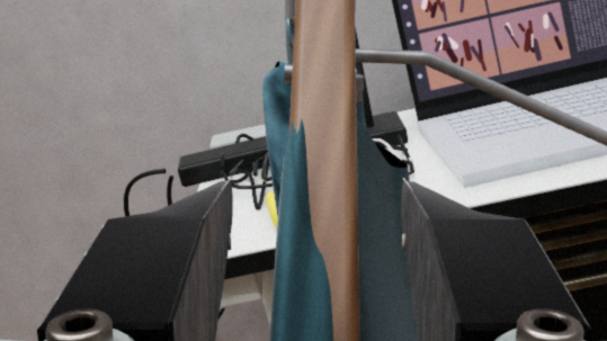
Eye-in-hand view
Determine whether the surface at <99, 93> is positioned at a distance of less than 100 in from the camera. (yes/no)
yes
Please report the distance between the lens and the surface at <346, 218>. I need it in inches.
around 5.0 in
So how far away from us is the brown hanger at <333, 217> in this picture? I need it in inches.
around 5.0 in
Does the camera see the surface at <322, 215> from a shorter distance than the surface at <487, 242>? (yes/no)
no
